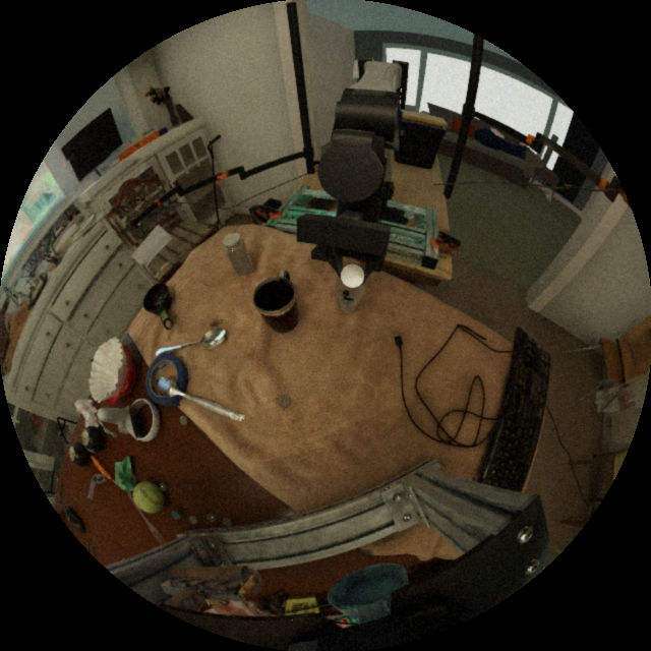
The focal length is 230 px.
how far away is the metal frame rack at column 404, row 498 from the camera in this shot
Round it. Reply in plain English. Roughly 24 centimetres from the viewpoint.
How much is the distance from the point at column 339, row 509 to the metal frame rack at column 404, row 498? Round it. Reply in plain English. 9 centimetres or so.
How far from the point at column 272, row 348 is the point at column 278, row 462? Round it. Reply in plain English. It comes to 21 centimetres.
Looking at this photo, what's the depth of the point at column 272, row 530? Round it. Reply in plain English. Maybe 23 centimetres.
Depth of the point at column 377, row 507 from the viewer? Round it. Reply in plain English. Estimated at 25 centimetres.
Camera distance of the point at column 339, row 509? Round it. Reply in plain English. About 25 centimetres.
How far does the point at column 278, row 462 lie from the point of view of this shot? Round it. Reply in plain English. That's 31 centimetres.
